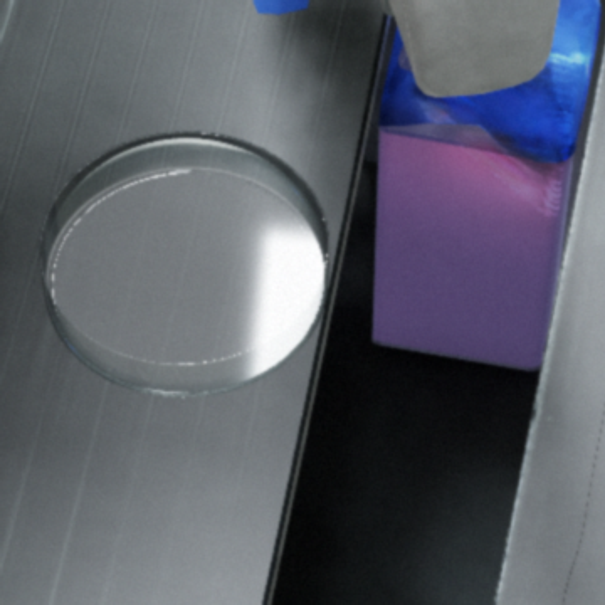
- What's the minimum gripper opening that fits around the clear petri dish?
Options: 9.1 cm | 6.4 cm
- 9.1 cm
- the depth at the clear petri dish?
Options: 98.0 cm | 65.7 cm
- 98.0 cm
